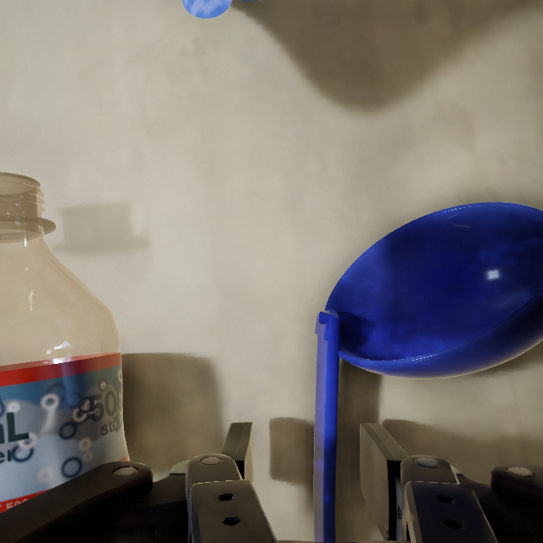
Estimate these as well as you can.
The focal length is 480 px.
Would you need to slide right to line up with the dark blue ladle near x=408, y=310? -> Yep
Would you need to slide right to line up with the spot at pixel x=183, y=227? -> Nope
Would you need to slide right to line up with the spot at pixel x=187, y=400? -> Nope
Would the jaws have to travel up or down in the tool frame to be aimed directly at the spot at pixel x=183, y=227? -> To aim directly at the spot at pixel x=183, y=227, the end effector must shift, in its own frame, up.
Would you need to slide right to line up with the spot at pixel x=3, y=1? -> Nope
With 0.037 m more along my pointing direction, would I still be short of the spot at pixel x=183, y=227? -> Nope
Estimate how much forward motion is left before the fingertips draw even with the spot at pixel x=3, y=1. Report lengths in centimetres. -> Along the tool axis, the spot at pixel x=3, y=1 sits beyond the tool tip by 2.4 cm.
